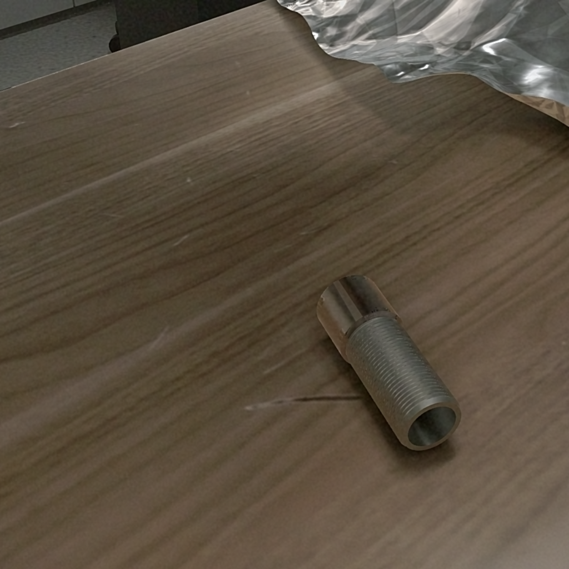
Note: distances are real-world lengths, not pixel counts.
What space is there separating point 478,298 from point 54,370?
153 millimetres

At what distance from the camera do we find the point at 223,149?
0.440m

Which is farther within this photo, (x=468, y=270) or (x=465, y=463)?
(x=468, y=270)

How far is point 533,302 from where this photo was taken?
345mm

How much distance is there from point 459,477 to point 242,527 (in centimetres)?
6.6

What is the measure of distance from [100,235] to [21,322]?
58 mm

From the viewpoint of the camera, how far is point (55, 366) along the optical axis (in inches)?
12.72

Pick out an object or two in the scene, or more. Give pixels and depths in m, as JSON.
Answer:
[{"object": "threaded metal cylinder", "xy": [402, 380], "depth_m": 0.284}]

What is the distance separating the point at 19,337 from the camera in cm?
33.6

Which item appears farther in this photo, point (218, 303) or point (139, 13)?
point (139, 13)

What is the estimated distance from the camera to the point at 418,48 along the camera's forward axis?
1.602 feet

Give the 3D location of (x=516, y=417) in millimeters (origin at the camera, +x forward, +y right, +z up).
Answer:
(299, 73, -42)

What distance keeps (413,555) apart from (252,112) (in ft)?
0.882

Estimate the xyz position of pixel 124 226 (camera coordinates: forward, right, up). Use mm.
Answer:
(390, -66, 24)

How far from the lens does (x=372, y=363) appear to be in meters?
0.294

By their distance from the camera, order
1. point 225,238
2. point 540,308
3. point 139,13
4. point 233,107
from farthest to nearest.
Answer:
1. point 139,13
2. point 233,107
3. point 225,238
4. point 540,308

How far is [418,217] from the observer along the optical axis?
1.283ft

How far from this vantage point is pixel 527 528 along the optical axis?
0.870 feet
